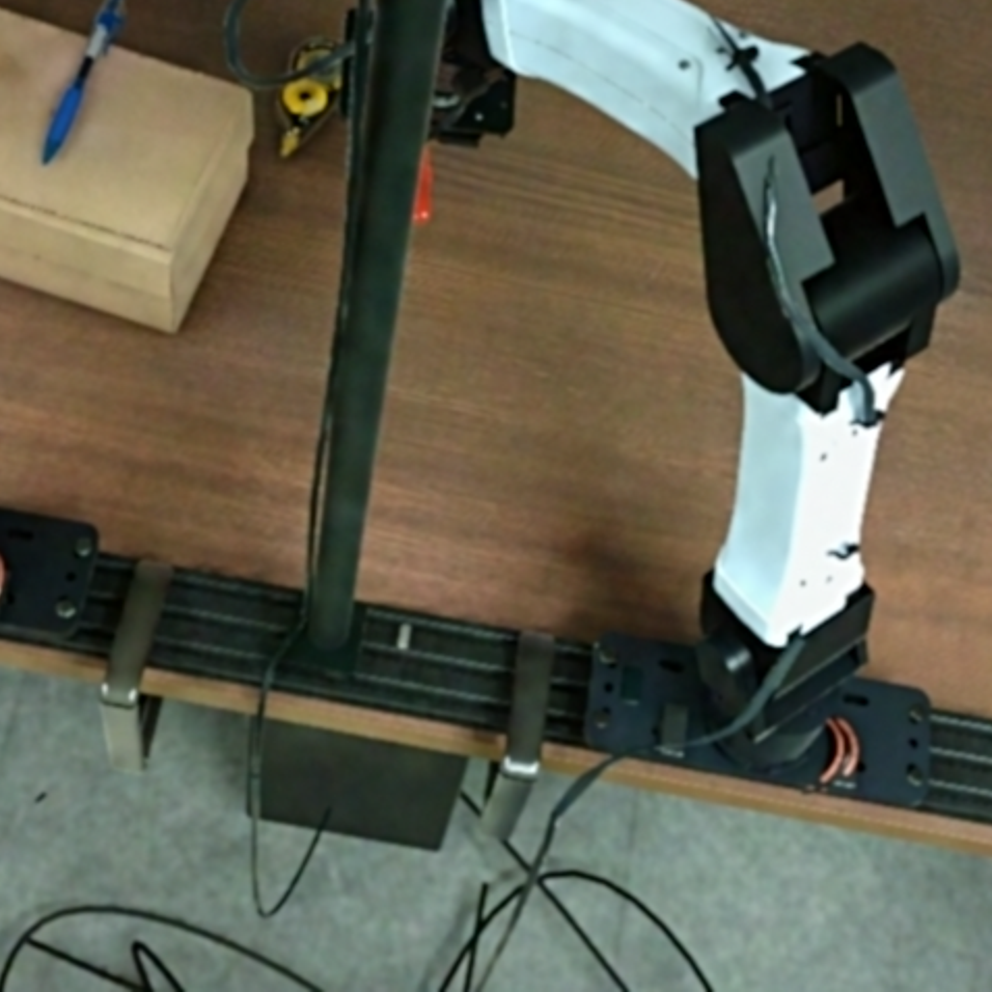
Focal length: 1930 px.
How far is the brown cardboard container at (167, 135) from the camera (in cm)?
123.7
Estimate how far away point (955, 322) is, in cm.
132.4
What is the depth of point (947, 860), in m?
1.90
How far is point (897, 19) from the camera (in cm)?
145.6
